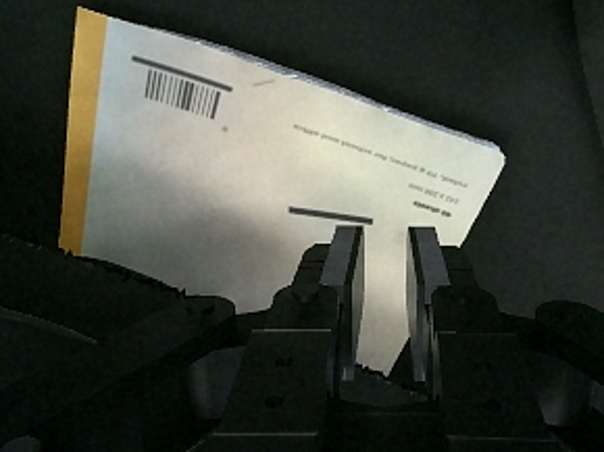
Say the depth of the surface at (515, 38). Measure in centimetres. It's 19.2 centimetres away.
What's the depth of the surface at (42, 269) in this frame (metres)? Close to 0.198 metres.
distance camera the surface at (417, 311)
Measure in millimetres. Roughly 125 millimetres from the viewpoint.
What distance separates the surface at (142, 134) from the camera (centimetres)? 22.2 centimetres or so.
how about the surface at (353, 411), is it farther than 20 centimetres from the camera no
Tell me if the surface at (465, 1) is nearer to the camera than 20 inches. yes
